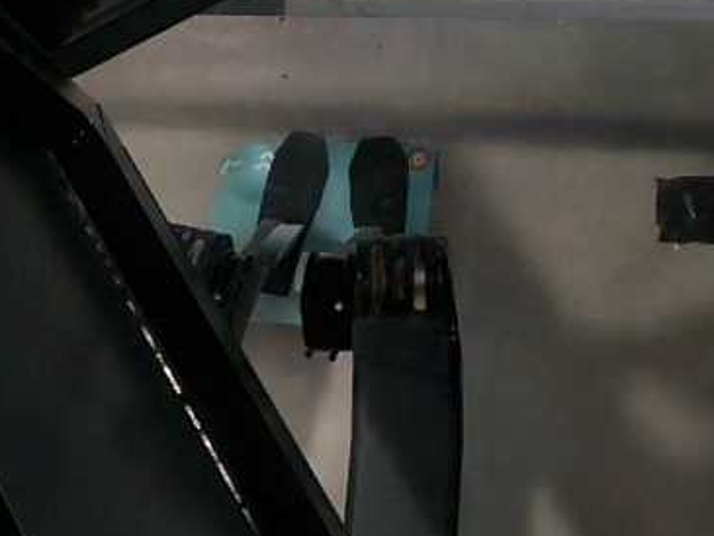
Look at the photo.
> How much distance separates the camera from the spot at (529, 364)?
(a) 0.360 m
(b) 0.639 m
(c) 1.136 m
c
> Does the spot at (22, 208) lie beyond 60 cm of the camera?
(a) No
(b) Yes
a
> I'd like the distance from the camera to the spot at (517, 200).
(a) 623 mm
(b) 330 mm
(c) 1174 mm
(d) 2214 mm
c
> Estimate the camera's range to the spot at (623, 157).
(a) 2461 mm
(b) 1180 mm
b
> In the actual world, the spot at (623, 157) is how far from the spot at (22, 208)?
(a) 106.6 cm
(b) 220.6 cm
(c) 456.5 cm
a
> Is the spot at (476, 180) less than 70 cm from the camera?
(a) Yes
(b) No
b
